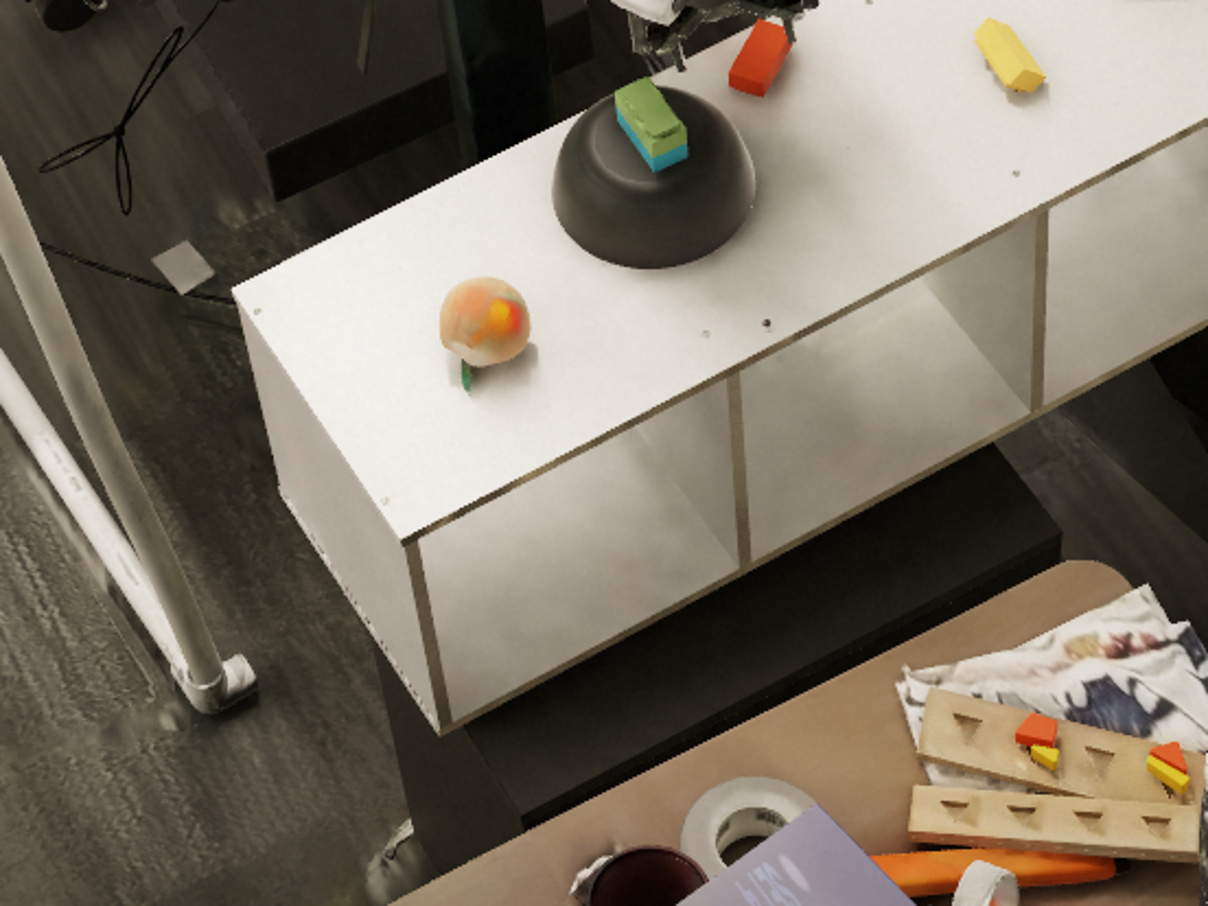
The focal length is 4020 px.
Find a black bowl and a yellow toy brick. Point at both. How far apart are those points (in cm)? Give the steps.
Black bowl: pixel (618, 191), depth: about 329.5 cm
Yellow toy brick: pixel (1018, 62), depth: about 336.3 cm
Offset in the image plane: about 35.6 cm
Depth offset = 336.3 - 329.5 = 6.8 cm
Straight-line distance = sqrt(offset in the image plane^2 + depth offset^2) = sqrt(35.6^2 + 6.8^2) = 36.2 cm
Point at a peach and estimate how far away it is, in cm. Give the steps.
Position in the image: (500, 314)
Edge pixels: (448, 291), (507, 359)
Size in the image = sqrt((507 - 448)^2 + (359 - 291)^2) = 90 px
True size: about 7.3 cm
Distance from the camera = focal length * true size / size in the image = 4020 * 7.3 / 90 = 326.1 cm
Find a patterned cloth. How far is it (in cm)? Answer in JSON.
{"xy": [1073, 679], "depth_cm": 313.2}
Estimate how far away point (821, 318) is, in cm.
327.5
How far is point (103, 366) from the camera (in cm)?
437.7
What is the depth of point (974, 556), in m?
3.492
